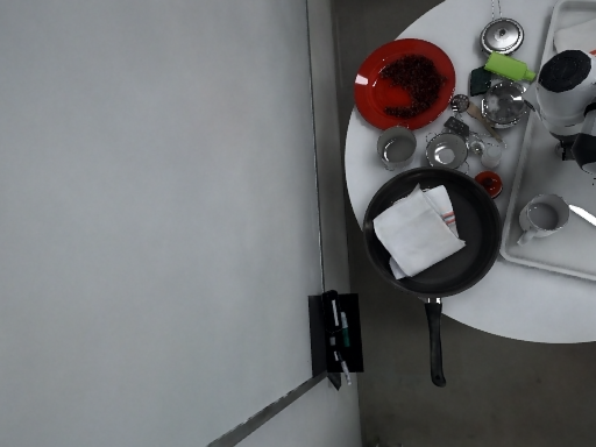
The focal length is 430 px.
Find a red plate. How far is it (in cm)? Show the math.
Location: (370, 103)
Edge pixels: (353, 84), (455, 84)
Apparent span = 455 - 353 = 102 px
Real span ~ 25.8 cm
Depth = focal length * real span / apparent span = 430 * 25.8 / 102 = 108.8 cm
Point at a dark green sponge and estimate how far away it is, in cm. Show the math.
Location: (484, 75)
Edge pixels: (480, 67), (480, 94)
Apparent span = 94 - 67 = 27 px
Real span ~ 7.0 cm
Depth = focal length * real span / apparent span = 430 * 7.0 / 27 = 111.5 cm
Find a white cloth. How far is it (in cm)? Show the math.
Location: (424, 245)
Edge pixels: (383, 245), (452, 211)
Apparent span = sqrt((452 - 383)**2 + (245 - 211)**2) = 77 px
Real span ~ 17.4 cm
Depth = focal length * real span / apparent span = 430 * 17.4 / 77 = 97.2 cm
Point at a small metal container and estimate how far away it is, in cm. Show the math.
Location: (454, 150)
Edge pixels: (426, 151), (469, 151)
Apparent span = 469 - 426 = 43 px
Real span ~ 10.0 cm
Depth = focal length * real span / apparent span = 430 * 10.0 / 43 = 100.0 cm
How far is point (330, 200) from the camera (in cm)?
152.7
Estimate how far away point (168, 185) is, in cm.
57.2
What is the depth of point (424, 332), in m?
1.70
